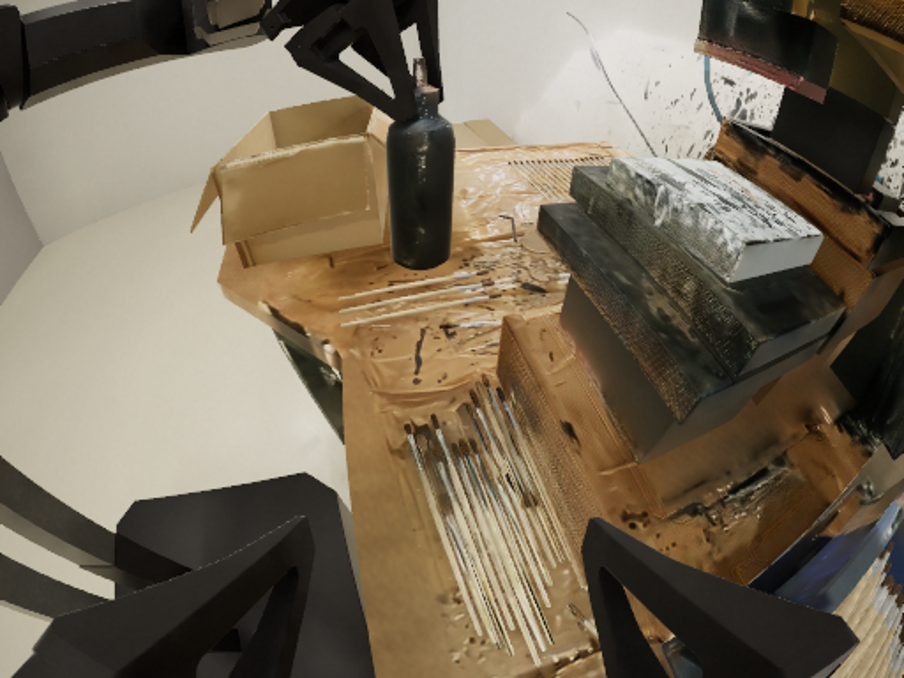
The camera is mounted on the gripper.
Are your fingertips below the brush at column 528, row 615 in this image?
No.
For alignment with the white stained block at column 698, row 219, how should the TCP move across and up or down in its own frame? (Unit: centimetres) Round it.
11 centimetres to the right, then 9 centimetres up.
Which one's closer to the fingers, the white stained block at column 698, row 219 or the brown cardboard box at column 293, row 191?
The white stained block.
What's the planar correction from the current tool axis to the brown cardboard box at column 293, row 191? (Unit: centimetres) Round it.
17 centimetres to the left, then 13 centimetres up.
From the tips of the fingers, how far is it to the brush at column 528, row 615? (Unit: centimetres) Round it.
18 centimetres.
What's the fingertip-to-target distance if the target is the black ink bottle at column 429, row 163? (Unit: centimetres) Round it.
20 centimetres.
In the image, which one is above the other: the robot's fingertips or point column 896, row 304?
Point column 896, row 304.
